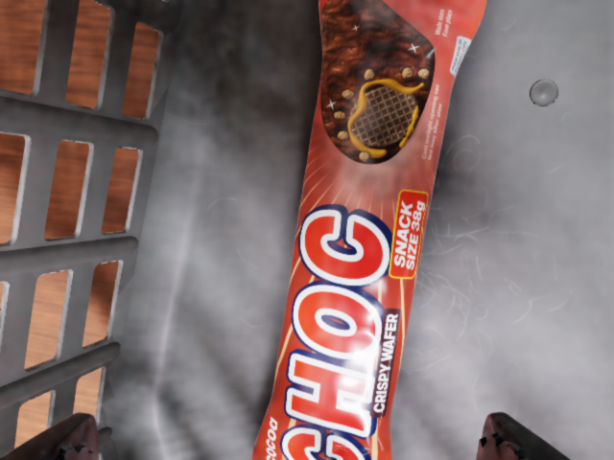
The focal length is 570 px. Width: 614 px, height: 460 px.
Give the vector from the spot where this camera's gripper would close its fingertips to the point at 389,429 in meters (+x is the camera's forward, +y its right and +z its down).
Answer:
(0.082, 0.027, 0.025)

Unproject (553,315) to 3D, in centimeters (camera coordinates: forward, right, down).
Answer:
(17.3, 7.5, 2.6)

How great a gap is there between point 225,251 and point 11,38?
13.7cm

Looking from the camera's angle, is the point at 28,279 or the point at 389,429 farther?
the point at 389,429

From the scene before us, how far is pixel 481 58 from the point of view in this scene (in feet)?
0.564

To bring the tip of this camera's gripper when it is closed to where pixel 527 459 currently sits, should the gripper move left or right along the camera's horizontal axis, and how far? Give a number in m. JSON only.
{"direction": "right", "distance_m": 0.030}

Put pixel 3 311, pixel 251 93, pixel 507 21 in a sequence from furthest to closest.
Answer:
pixel 251 93 → pixel 507 21 → pixel 3 311

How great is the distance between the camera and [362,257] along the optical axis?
0.540ft

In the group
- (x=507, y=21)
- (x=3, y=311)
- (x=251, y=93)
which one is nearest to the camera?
(x=3, y=311)

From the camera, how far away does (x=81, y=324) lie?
171 millimetres

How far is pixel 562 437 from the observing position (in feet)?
0.575

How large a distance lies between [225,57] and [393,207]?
0.079 metres

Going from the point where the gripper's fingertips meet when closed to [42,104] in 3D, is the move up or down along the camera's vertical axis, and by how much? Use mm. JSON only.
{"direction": "up", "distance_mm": 67}

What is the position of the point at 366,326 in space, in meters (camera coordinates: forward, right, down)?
(0.166, 0.018, 0.028)

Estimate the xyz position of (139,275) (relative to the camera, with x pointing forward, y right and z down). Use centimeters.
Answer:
(19.4, -5.7, 1.6)

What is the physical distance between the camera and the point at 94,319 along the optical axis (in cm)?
24.1

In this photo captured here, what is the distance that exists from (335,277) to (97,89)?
0.135 metres

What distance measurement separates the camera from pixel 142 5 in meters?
0.160

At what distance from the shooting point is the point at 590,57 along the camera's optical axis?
165 mm

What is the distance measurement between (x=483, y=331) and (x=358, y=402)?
0.149 ft

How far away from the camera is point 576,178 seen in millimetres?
168

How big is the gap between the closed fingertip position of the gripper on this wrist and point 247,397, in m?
0.109

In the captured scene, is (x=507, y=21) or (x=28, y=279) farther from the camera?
(x=507, y=21)

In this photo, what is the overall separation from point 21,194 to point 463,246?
126 mm

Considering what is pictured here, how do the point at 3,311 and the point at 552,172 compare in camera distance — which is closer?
the point at 3,311

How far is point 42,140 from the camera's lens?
0.139 meters
